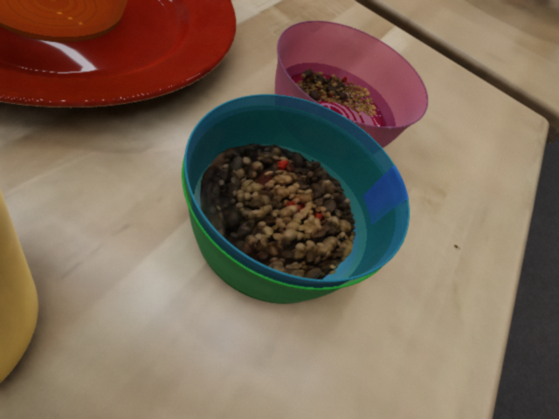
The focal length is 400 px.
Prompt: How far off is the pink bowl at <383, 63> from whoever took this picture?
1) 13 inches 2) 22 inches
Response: 1) 13 inches

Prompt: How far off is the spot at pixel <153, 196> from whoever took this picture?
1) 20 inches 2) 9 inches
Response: 2) 9 inches

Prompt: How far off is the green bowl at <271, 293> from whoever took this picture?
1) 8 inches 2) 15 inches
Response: 1) 8 inches

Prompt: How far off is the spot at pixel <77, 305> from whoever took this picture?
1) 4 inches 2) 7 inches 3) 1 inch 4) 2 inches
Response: 2) 7 inches

